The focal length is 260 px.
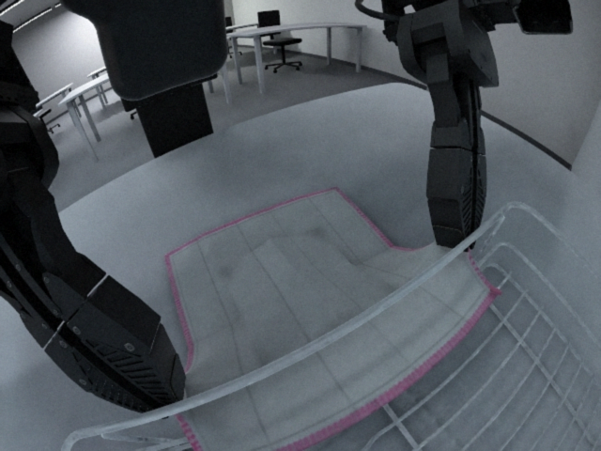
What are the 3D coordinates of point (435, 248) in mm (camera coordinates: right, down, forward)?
(110, 19, 195)

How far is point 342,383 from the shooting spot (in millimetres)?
132

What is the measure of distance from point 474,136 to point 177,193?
0.374 m

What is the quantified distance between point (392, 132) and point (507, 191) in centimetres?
23.6

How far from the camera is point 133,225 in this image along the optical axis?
32.1cm

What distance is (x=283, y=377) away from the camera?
0.461 ft

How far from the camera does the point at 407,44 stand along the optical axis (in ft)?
0.485

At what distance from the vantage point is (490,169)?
1.230ft

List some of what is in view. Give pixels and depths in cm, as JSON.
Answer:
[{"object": "wire dish rack", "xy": [461, 246], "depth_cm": 15.3}]

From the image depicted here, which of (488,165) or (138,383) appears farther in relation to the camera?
(488,165)

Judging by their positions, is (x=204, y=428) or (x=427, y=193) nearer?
(x=204, y=428)

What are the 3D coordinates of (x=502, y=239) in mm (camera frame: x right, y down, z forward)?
(263, 18, 271)

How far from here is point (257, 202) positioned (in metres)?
0.336

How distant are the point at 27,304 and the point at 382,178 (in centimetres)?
39.2

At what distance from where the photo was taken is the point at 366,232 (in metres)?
0.279

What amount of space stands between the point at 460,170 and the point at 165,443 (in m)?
0.260

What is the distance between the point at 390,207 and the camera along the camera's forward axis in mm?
319

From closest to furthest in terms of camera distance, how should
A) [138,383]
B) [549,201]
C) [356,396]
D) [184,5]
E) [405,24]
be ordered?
[138,383]
[356,396]
[405,24]
[184,5]
[549,201]
